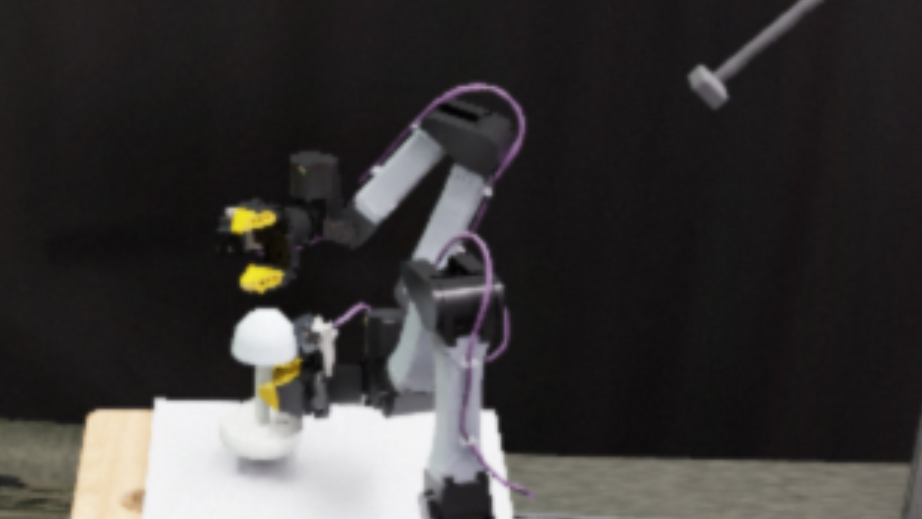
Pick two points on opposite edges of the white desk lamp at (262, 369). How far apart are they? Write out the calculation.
Physical size: about 20.8 cm
Edges: (262, 309), (262, 458)
Size in the image = 458 - 309 = 149 px
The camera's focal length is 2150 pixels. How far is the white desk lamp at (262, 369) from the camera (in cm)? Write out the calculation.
Distance from the camera = focal length * physical size / size in the image = 2150 * 20.8 / 149 = 300.1 cm
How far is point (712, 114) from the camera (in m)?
3.929
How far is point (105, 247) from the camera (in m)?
4.080
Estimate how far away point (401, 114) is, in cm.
391.9
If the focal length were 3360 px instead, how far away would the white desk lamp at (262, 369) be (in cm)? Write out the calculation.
Distance from the camera = focal length * physical size / size in the image = 3360 * 20.8 / 149 = 469.0 cm
